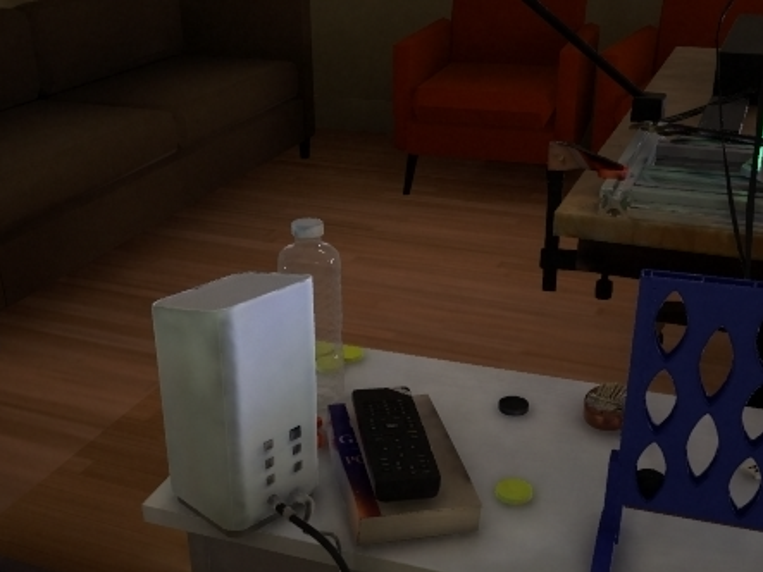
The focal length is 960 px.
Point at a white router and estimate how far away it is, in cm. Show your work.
Position in the image: (240, 397)
Opposite edges: (231, 275), (242, 537)
Apparent size = sqrt((242 - 231)^2 + (537 - 275)^2) = 262 px
Physical size ≈ 22.0 cm
Distance from the camera = focal length * physical size / apparent size = 960 * 22.0 / 262 = 80.6 cm
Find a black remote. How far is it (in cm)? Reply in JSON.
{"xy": [403, 438], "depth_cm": 85.5}
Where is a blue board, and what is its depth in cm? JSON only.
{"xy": [681, 488], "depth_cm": 74.5}
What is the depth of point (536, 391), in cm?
103.4
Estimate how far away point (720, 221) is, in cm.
116.7
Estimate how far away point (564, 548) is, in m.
0.799
